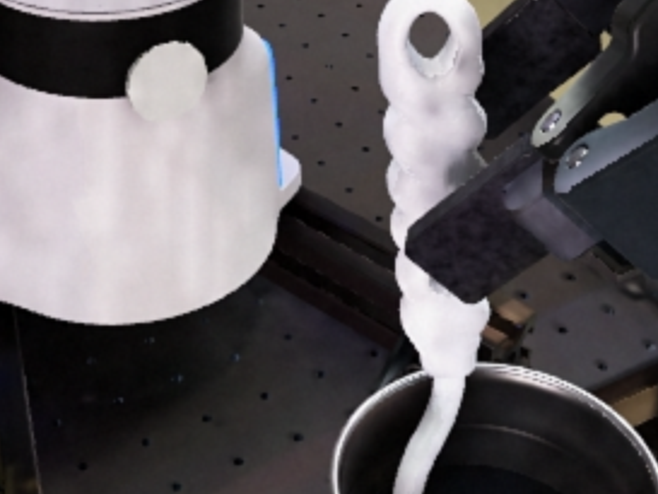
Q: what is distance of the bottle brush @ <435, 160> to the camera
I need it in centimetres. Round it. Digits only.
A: 29
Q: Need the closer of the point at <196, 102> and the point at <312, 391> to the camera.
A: point at <196, 102>
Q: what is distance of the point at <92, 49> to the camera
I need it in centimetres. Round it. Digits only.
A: 50
